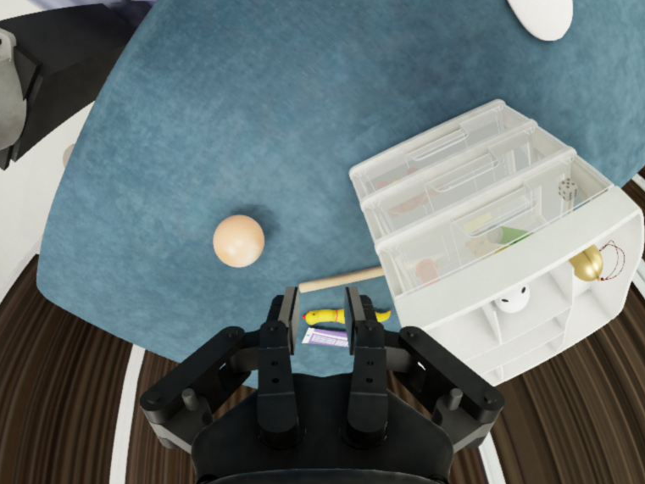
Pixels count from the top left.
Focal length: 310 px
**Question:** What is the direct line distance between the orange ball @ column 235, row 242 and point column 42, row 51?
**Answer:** 362 mm.

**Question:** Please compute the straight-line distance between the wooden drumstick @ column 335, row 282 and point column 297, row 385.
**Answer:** 362 mm.

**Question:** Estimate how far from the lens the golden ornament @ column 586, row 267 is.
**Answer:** 174 mm.

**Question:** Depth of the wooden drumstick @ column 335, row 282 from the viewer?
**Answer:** 465 mm.

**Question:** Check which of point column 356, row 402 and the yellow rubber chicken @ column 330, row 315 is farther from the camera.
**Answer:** The yellow rubber chicken @ column 330, row 315.

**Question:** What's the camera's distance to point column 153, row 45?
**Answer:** 228 mm.

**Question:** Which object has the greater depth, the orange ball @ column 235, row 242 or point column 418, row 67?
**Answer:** The orange ball @ column 235, row 242.

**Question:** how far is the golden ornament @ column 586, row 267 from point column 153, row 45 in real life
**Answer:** 420 mm.

